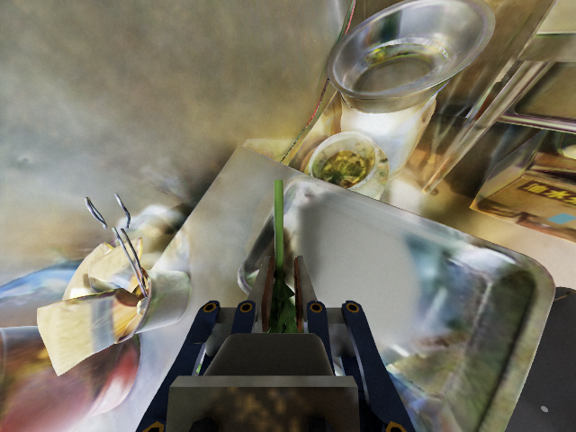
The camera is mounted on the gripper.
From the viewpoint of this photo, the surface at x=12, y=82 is 0.263 m away.
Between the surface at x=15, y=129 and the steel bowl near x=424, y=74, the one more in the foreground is the surface at x=15, y=129.
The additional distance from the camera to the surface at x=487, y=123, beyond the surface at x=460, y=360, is 0.344 m.
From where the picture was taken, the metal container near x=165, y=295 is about 0.378 m away.
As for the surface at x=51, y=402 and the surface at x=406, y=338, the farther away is the surface at x=51, y=402.
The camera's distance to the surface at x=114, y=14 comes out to 0.301 m.
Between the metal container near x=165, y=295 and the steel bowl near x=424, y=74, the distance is 1.106 m.
